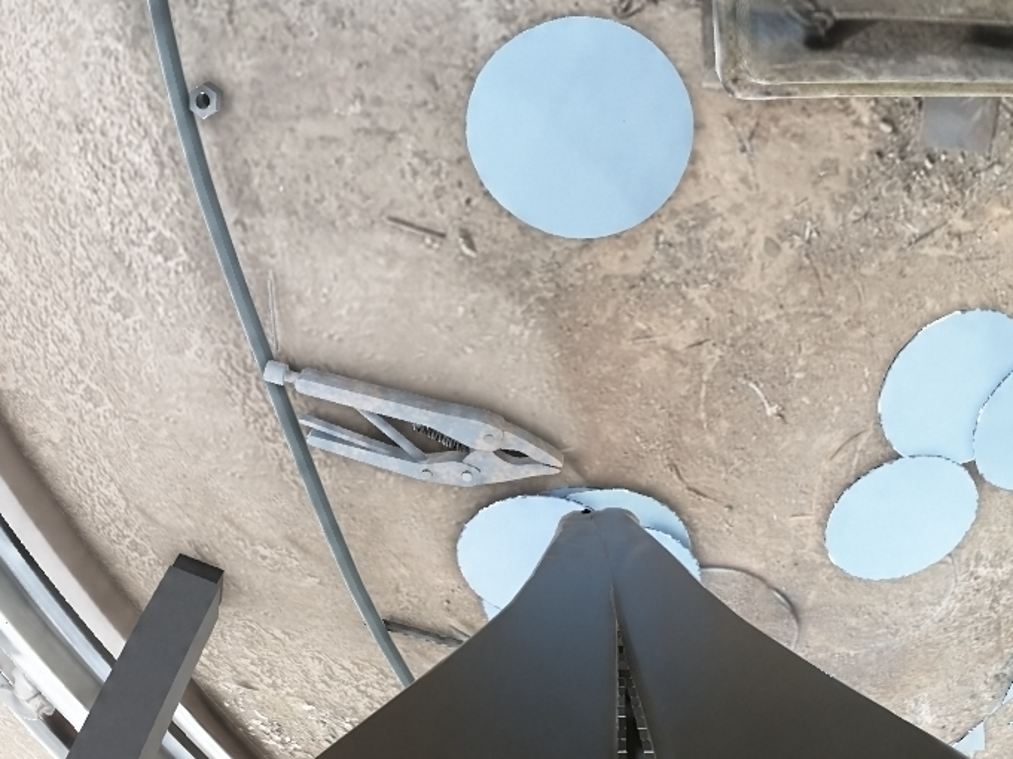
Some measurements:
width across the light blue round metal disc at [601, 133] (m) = 0.116
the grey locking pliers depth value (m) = 0.457
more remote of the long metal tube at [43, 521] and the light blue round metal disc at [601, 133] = long metal tube
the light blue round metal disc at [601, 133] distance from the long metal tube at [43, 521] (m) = 0.517
